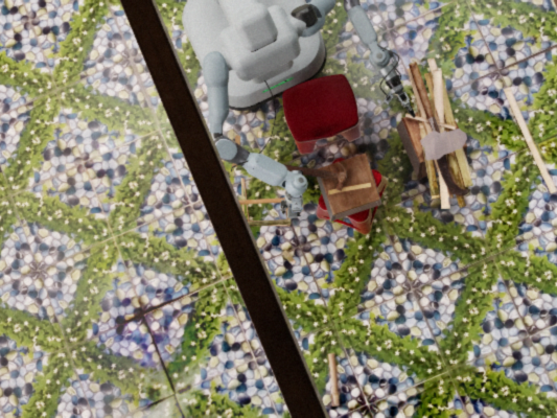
Give me the depth of the loose light wooden strip located at [531, 140]. Use m. Answer: about 4.72m
How far away from the viewer does the flat grey sheet located at [437, 147] sit? Use m. Answer: about 4.41m
Depth of the brown wooden block located at [365, 202] from the viewer? Use m. Answer: about 4.38m
how far is it the loose light wooden strip located at [531, 140] to the flat grey sheet located at [437, 147]
Use m. Answer: about 0.58m
Along the viewing direction, how far away is the spot at [218, 129]? Use m. Answer: about 4.21m
Could you check if the red stool located at [309, 113] is closer to the camera than 6.1m? Answer: yes
